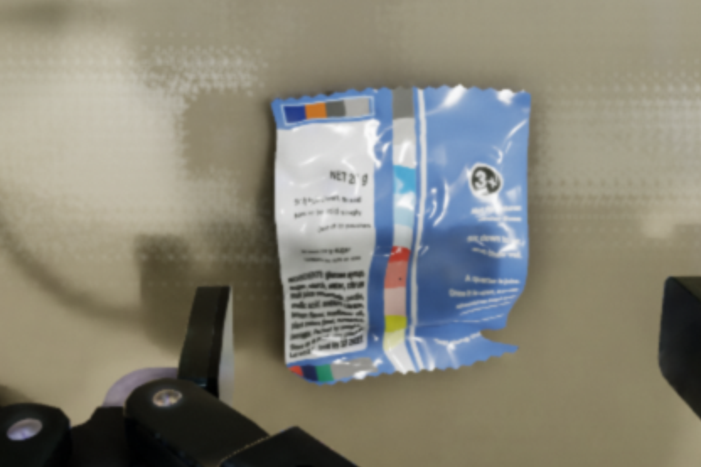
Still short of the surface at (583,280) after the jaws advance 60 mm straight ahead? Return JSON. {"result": false}
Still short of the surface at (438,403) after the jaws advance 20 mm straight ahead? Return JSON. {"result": true}
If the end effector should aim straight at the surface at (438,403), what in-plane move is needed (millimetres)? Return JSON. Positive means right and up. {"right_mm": 13, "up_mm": -54}
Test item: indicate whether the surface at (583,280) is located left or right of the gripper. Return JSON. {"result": "right"}
